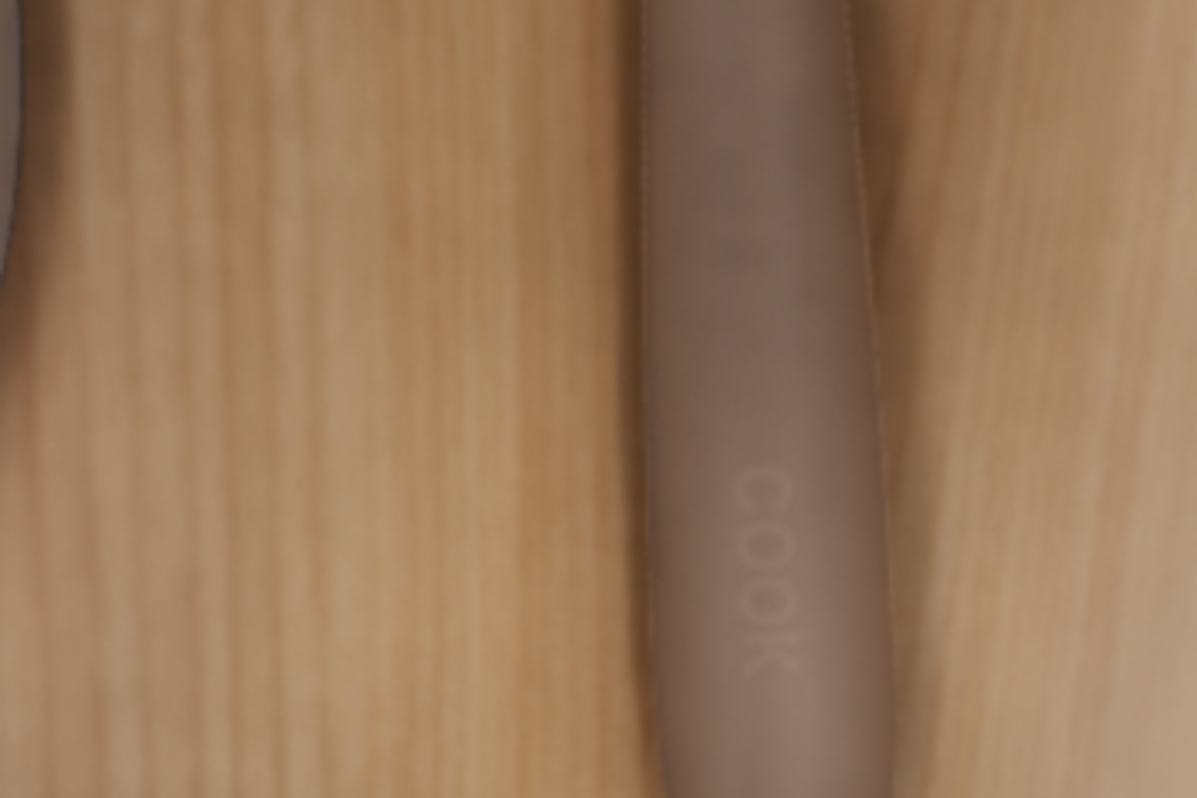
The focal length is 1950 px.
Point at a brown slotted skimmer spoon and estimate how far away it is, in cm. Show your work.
Position in the image: (796, 478)
Edges: (646, 396), (878, 388)
Size in the image = sqrt((878 - 646)^2 + (396 - 388)^2) = 232 px
Actual size: about 2.2 cm
Distance from the camera = focal length * actual size / size in the image = 1950 * 2.2 / 232 = 18.5 cm
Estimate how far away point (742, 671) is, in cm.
18.8
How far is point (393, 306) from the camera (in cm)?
19.8
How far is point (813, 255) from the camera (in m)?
0.178
